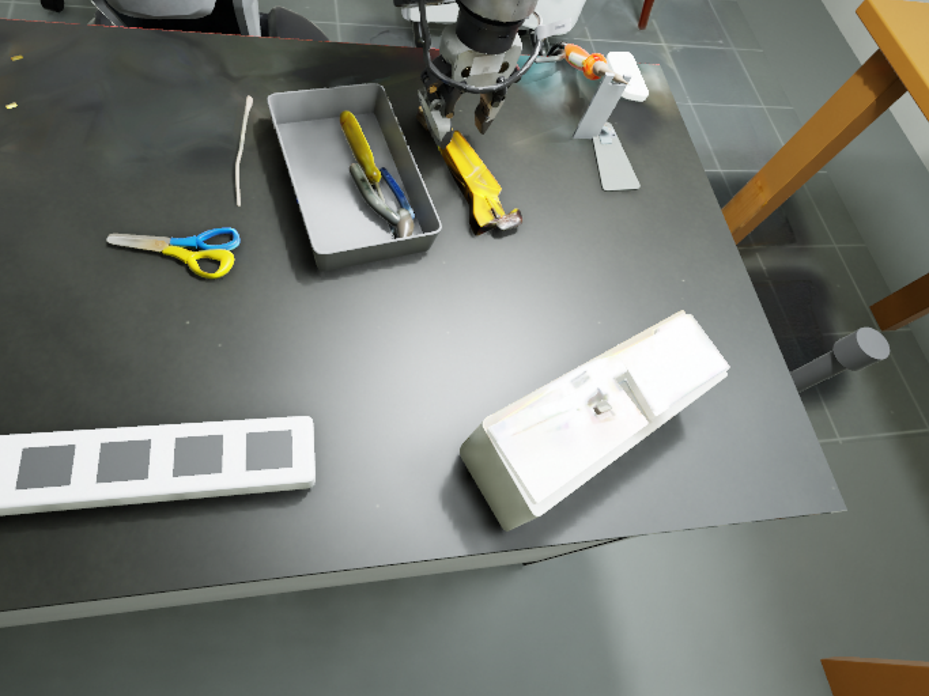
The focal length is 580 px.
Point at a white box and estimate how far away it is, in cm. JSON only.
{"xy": [590, 408], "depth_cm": 46.1}
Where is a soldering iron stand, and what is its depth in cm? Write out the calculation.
Position in the image: (610, 180)
Opposite edges: (596, 90), (610, 191)
Size in the image = sqrt((610 - 596)^2 + (191 - 90)^2) = 102 px
Actual size: about 11.5 cm
Distance from the camera = focal length * actual size / size in the image = 580 * 11.5 / 102 = 65.4 cm
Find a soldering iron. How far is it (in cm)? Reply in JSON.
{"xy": [588, 61], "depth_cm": 69.2}
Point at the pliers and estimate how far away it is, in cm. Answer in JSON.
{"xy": [404, 220], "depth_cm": 59.3}
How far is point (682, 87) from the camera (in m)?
2.084
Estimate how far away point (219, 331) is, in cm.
53.0
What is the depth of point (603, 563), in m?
1.287
